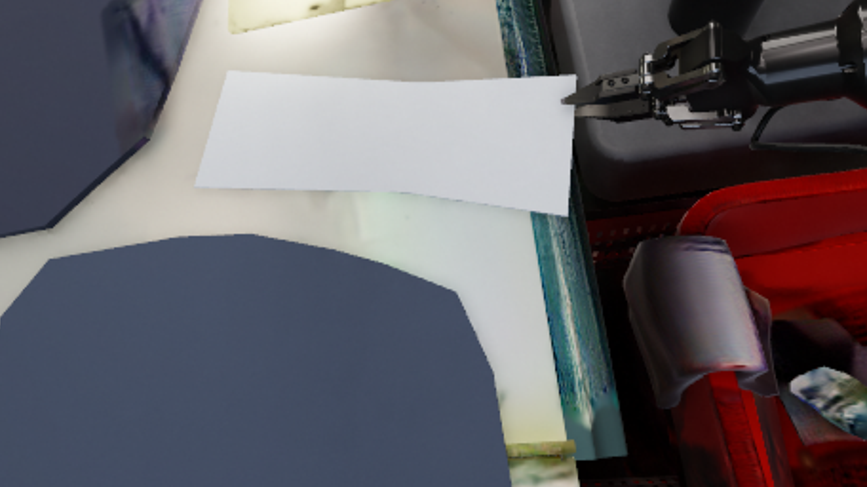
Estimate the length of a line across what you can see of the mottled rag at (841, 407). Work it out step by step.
True size ≈ 5.4 cm
Endpoints: (831, 422), (859, 382)
Apparent size = √((859 − 831)² + (422 − 382)²) = 49 px
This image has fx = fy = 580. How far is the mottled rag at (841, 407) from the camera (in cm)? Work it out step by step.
Distance = focal length × true size ÷ apparent size = 580 × 5.4 ÷ 49 = 63.9 cm
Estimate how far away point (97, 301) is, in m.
0.512
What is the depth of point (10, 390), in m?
0.501
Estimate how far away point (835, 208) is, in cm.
58.3
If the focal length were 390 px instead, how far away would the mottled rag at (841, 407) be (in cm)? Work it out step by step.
Distance = focal length × true size ÷ apparent size = 390 × 5.4 ÷ 49 = 43.0 cm
